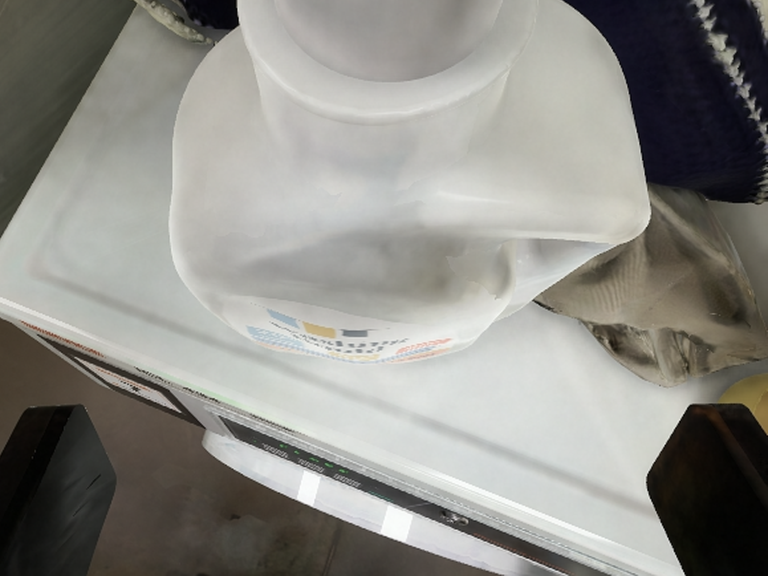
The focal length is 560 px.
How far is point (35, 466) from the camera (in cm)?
6.9
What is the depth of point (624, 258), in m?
0.343
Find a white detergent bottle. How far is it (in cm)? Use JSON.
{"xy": [468, 201], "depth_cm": 13.4}
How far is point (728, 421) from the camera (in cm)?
7.4
